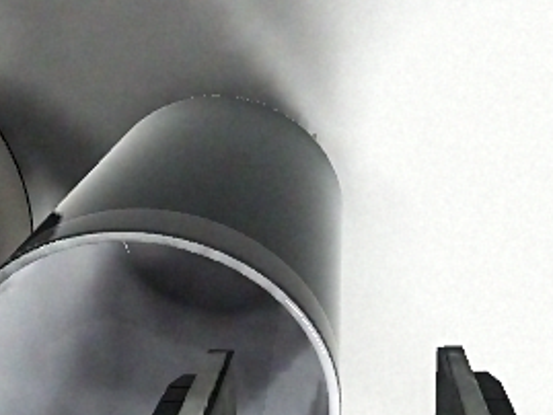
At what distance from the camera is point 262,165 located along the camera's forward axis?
0.601 ft

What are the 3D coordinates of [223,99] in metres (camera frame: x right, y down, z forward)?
(-0.017, -0.037, 0.222)

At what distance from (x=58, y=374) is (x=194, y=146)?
7.5 cm

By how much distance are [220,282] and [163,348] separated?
32mm

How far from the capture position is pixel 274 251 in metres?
0.151

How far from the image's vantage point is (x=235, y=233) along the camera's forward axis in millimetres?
148

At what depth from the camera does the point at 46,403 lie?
193 mm

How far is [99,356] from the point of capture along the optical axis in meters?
0.218

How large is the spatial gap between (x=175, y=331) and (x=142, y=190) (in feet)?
0.326

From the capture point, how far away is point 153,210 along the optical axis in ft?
0.484

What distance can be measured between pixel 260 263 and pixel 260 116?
0.273ft

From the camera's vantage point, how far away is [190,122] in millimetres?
201

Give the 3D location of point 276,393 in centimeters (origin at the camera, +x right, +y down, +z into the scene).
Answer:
(0.1, 5.4, 20.7)

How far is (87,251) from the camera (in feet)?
0.747

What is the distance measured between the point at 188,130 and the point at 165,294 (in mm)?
84

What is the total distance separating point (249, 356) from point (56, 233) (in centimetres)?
10.4

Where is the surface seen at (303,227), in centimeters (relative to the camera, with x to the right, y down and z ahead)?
(0.8, 0.4, 17.2)

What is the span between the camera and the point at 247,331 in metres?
0.245
